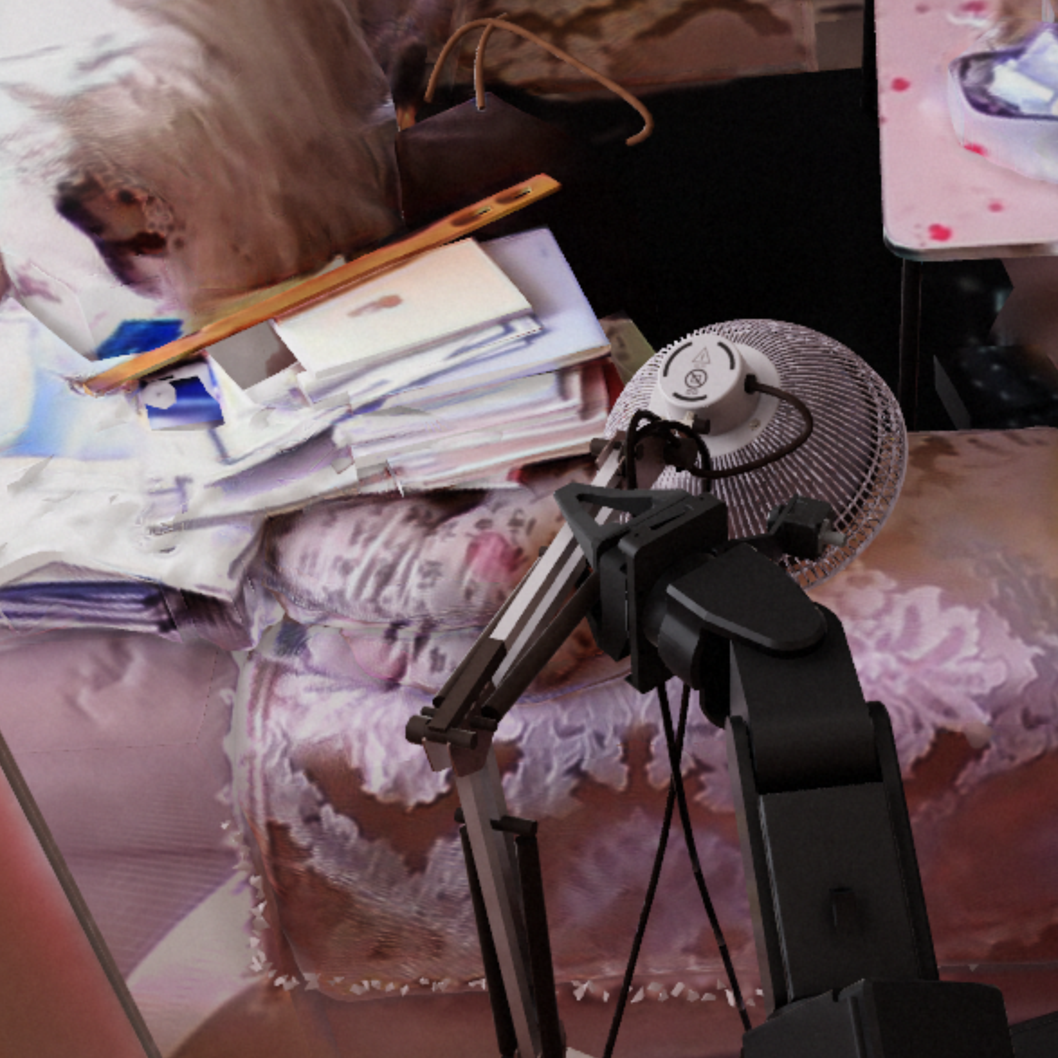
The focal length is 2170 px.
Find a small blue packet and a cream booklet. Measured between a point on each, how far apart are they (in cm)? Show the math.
Small blue packet: pixel (204, 408), depth ~ 169.8 cm
Cream booklet: pixel (397, 312), depth ~ 174.9 cm
Offset across the image ~ 16.7 cm
Depth offset = 174.9 - 169.8 = 5.1 cm
Straight-line distance = sqrt(offset across the image**2 + depth offset**2) = sqrt(16.7**2 + 5.1**2) = 17.5 cm
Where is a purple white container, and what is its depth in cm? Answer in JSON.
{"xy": [1049, 121], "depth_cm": 178.7}
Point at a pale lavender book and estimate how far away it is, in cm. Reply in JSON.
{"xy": [523, 346], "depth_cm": 169.1}
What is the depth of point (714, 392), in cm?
129.1
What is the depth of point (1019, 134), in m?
1.793
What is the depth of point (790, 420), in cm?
131.5
